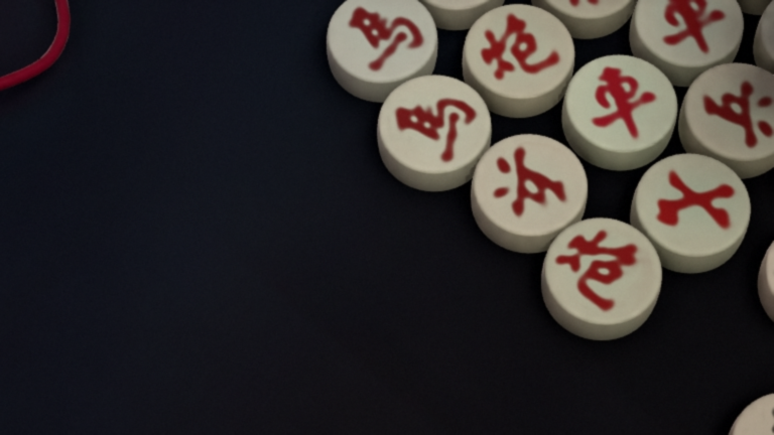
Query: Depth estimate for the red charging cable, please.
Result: 42.3 cm
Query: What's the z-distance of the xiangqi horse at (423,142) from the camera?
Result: 41.1 cm
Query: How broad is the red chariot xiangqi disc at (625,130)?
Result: 2.7 cm
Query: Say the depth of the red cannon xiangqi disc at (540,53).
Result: 42.2 cm
